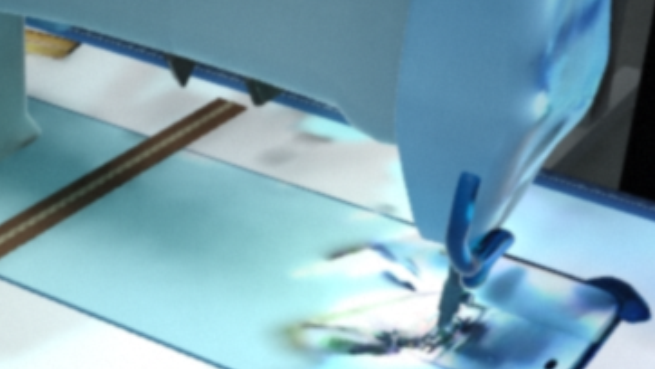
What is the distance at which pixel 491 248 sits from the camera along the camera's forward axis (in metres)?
0.70

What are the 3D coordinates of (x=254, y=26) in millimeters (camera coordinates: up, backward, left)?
(71, -702, 33)

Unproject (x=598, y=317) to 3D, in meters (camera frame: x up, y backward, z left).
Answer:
(-0.067, -0.793, -0.136)

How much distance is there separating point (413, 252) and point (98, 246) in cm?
16.8

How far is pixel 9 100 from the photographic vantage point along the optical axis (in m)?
0.90

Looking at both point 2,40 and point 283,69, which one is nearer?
point 283,69

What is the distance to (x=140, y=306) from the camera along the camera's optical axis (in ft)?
2.52

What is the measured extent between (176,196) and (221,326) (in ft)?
0.44

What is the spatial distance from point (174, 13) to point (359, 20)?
0.10 meters

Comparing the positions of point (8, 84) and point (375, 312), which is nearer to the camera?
point (375, 312)

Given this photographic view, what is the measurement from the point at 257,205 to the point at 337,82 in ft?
0.63

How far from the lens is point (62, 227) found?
833mm

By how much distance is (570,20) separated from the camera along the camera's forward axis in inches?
26.30

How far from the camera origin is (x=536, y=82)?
25.52 inches

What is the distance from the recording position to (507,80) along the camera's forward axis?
0.65 metres

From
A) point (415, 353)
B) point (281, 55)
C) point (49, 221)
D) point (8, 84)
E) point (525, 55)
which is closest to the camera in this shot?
point (525, 55)

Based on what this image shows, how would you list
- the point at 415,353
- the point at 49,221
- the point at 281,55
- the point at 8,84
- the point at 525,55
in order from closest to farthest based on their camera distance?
the point at 525,55 → the point at 281,55 → the point at 415,353 → the point at 49,221 → the point at 8,84

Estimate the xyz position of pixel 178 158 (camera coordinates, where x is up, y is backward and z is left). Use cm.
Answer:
(1.6, -91.3, 8.8)

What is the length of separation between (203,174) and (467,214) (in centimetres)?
27.2

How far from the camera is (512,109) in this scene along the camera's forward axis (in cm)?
65.0

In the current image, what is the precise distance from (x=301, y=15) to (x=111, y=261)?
7.59 inches

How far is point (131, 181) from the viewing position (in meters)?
0.88

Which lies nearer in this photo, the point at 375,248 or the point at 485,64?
the point at 485,64
